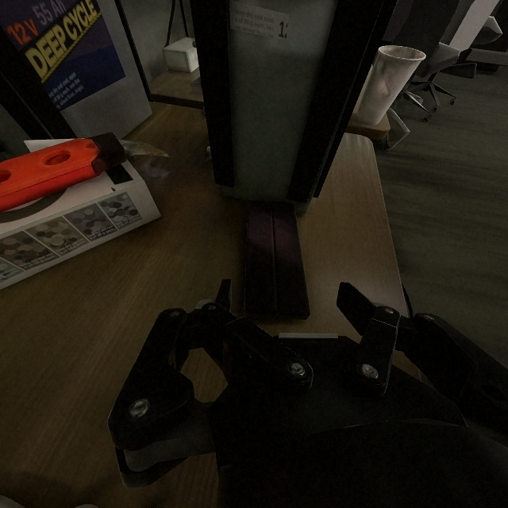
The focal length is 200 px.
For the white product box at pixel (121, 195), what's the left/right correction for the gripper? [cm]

left: 16.7cm

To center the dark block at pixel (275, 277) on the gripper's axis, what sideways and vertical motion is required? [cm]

left: 0.1cm and down: 1.2cm

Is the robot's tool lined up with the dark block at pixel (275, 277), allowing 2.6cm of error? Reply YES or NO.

YES

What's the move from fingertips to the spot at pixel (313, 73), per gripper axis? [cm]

right: 2.4cm, up: 16.7cm and forward: 4.4cm

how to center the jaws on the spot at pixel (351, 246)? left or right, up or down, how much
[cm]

right: 10.4cm and up: 0.7cm

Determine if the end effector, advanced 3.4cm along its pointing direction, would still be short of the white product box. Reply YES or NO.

YES

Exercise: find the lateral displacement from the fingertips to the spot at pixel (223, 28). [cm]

left: 4.7cm

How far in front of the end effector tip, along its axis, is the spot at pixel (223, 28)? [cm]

4.3cm

